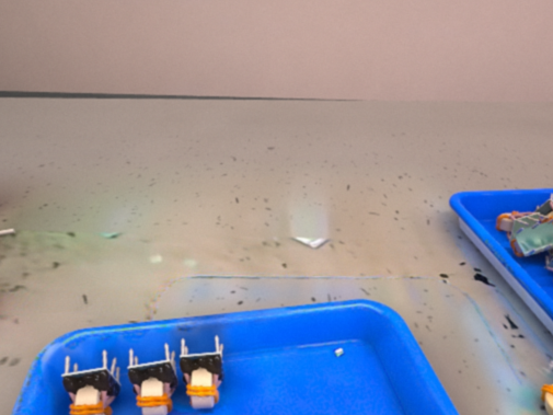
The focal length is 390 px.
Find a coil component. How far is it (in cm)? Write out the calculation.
Pixel: (199, 369)
Endpoints: (183, 372), (224, 371)
Span in the image = √((224 - 183)² + (372 - 371)²) = 41 px
True span ≈ 2.6 cm
Distance = focal length × true span / span in the image = 390 × 2.6 / 41 = 24.7 cm
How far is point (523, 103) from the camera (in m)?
0.823
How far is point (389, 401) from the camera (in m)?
0.260
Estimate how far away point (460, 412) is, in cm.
25.8
